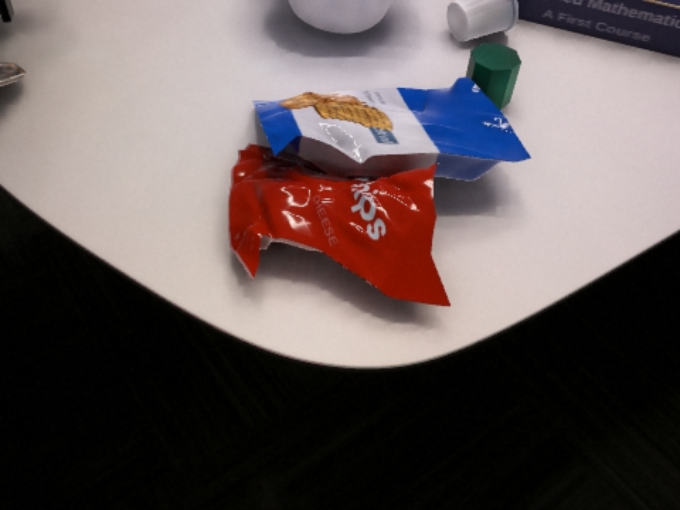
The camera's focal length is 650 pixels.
- Could you check if the surface at 67,190 is closer to the camera than 30 cm?
a) Yes
b) No
- b
- Taking depth into account, what's the distance between the red chips bag seen at 327,207 and the surface at 115,370?
a) 28.0 cm
b) 49.9 cm
c) 158.0 cm
d) 88.8 cm
- d
- Tell me the distance from the viewpoint to the red chips bag seen at 327,207.
a) 39.4 cm
b) 21.7 cm
- a
- Camera-wise, the surface at 115,370 or the blue snack bag seen at 381,138, which is closer?
a) the surface at 115,370
b) the blue snack bag seen at 381,138
- b
- depth from camera for the surface at 599,208
a) 158.6 cm
b) 46.2 cm
c) 85.6 cm
- b
- For the surface at 187,439 and the surface at 310,203, whose distance to the camera is larger?
a) the surface at 187,439
b) the surface at 310,203
- a
